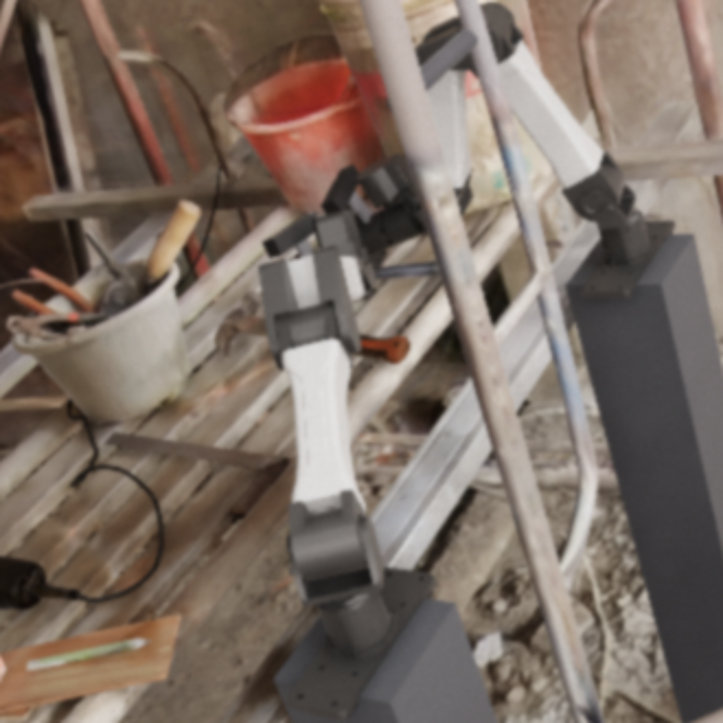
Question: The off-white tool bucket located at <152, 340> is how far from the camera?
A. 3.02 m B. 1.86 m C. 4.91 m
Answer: B.

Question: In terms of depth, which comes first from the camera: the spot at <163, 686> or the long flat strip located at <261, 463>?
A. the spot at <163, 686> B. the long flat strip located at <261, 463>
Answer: B.

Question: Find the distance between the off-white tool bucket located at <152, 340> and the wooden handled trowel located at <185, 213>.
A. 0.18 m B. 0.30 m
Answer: A.

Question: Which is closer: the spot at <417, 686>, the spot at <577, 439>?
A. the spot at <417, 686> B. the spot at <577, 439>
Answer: A.

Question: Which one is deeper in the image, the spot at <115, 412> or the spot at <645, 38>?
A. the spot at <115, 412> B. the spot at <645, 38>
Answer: B.

